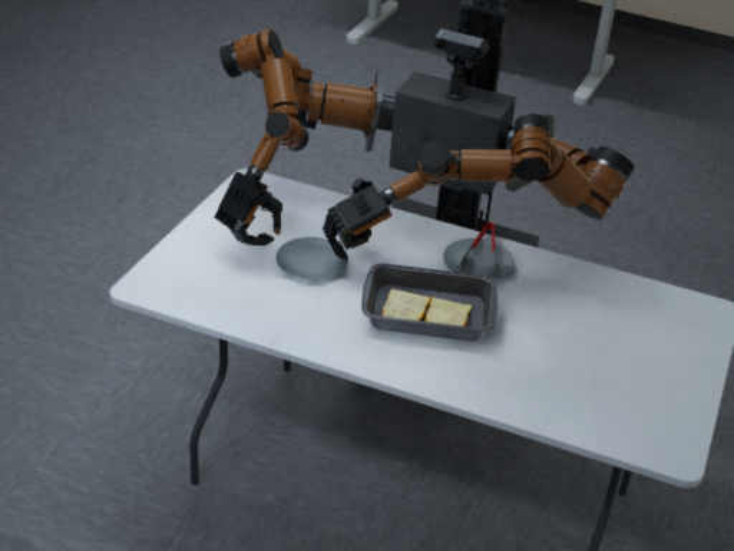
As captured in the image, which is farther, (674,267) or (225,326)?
(674,267)

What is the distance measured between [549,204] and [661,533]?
1822 mm

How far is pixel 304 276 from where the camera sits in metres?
3.19

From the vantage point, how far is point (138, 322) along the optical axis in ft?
13.64

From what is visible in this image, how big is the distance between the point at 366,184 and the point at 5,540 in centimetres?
146.7

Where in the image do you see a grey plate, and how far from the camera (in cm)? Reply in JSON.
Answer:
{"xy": [308, 256], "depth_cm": 327.3}

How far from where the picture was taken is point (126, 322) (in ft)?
13.63

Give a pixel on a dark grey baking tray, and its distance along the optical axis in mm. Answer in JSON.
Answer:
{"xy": [403, 280], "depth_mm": 3177}

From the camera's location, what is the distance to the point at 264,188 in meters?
3.11

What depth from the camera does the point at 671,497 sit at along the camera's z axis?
11.926 feet

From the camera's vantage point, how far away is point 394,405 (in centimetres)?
389.3

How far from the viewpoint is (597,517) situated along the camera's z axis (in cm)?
354.8

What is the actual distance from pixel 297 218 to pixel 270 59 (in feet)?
1.59

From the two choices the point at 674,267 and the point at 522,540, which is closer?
the point at 522,540

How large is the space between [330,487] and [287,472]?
0.15 m

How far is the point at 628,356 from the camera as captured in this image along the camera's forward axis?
3.02 metres

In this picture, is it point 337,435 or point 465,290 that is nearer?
point 465,290

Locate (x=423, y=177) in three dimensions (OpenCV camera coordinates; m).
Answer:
(0.154, -0.267, 3.126)

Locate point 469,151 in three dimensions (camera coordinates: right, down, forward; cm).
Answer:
(27.3, -33.0, 306.4)
